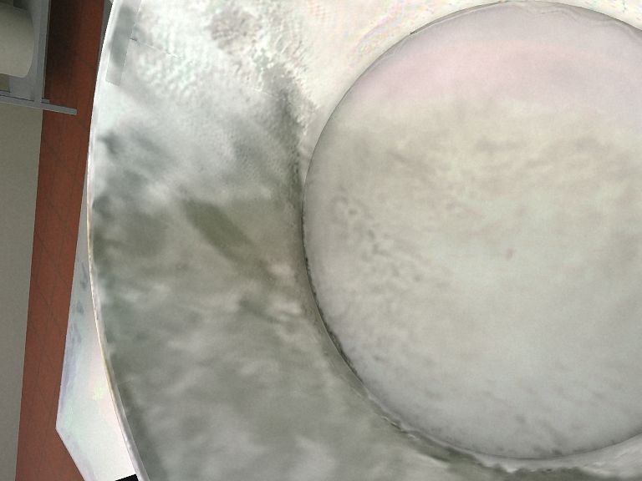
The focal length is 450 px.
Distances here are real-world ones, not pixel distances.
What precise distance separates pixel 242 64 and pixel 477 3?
0.259 ft

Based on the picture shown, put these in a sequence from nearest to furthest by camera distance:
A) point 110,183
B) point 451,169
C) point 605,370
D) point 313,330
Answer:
point 605,370
point 110,183
point 451,169
point 313,330

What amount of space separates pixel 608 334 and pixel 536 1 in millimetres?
98

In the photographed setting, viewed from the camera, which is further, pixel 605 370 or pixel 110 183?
pixel 110 183

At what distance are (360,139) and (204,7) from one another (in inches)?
2.94

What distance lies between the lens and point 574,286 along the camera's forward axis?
128mm

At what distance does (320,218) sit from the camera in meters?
0.19

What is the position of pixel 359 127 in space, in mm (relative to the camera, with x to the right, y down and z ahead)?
(15, -45, 179)

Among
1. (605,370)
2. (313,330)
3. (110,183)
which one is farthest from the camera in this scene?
(313,330)

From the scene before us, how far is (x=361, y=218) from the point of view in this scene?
0.18 metres

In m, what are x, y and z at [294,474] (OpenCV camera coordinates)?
(-0.008, 0.070, 0.133)

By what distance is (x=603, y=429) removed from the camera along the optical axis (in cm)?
12.1

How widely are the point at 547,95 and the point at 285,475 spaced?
0.455 feet

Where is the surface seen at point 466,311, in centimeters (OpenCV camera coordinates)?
(5.0, 2.4, 15.3)

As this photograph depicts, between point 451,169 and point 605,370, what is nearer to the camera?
point 605,370

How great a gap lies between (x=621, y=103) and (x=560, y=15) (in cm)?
3.2

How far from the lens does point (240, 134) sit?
0.17 metres

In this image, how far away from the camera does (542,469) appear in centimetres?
12.8

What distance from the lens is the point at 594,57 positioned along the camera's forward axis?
0.409 ft

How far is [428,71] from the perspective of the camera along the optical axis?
16.0 centimetres

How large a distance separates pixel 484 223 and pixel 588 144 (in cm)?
4.1

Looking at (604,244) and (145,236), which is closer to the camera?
(604,244)

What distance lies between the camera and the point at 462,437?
0.15m
